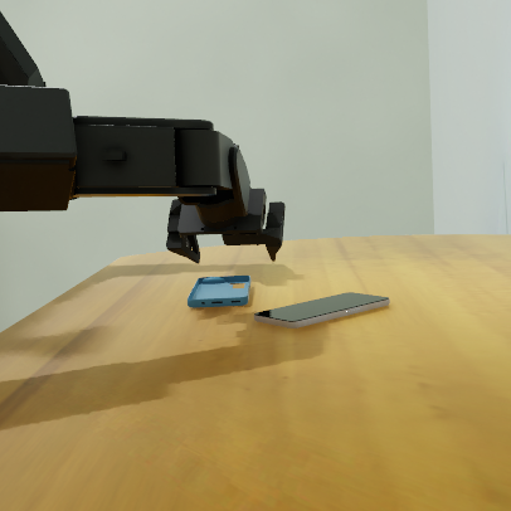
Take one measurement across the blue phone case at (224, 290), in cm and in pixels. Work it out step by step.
Actual size ~ 8.6 cm
Opposite edges: (190, 292), (250, 290)
Size in the image = sqrt((250 - 190)**2 + (292 - 290)**2) = 60 px
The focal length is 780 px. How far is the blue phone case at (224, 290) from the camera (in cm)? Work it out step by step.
Depth = focal length * actual size / size in the image = 780 * 8.6 / 60 = 111.8 cm
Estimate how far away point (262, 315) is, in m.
0.900
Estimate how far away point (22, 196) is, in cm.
74.9
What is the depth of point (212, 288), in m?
1.124
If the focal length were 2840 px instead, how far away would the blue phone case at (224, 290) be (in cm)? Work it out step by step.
Depth = focal length * actual size / size in the image = 2840 * 8.6 / 60 = 407.1 cm
